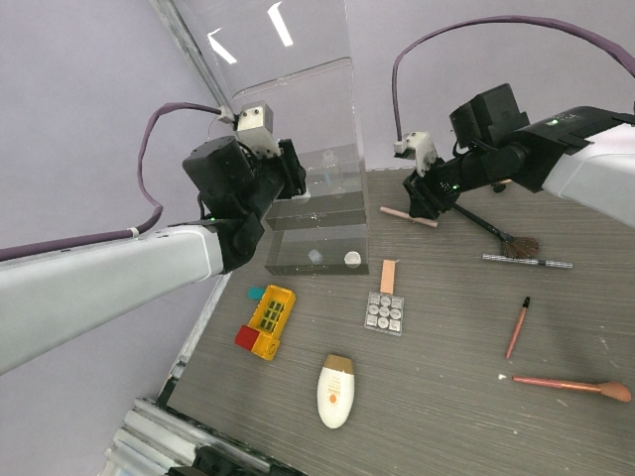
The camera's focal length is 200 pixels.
Do you think the point at (x=74, y=45) or the point at (x=521, y=206) is closer to the camera?

The point at (x=74, y=45).

What is the direct line distance between the white sun cream bottle located at (x=339, y=396) and the point at (x=555, y=25)?

About 58 cm.

the camera and the point at (x=555, y=25) less than 55 cm apart? (Y/N)

Y.

Based on this photo, what's the distance between the wooden block located at (x=388, y=284) and the point at (x=148, y=247)?

About 39 cm.

Which is the more faraway one, the white sun cream bottle located at (x=339, y=396) or the fan makeup brush located at (x=520, y=246)?

The fan makeup brush.

Now find how far the fan makeup brush located at (x=520, y=246) is from the point at (x=74, y=45).

About 88 cm.

Which one is more distant from the lens: the point at (x=148, y=247) or the point at (x=83, y=385)?

The point at (x=83, y=385).

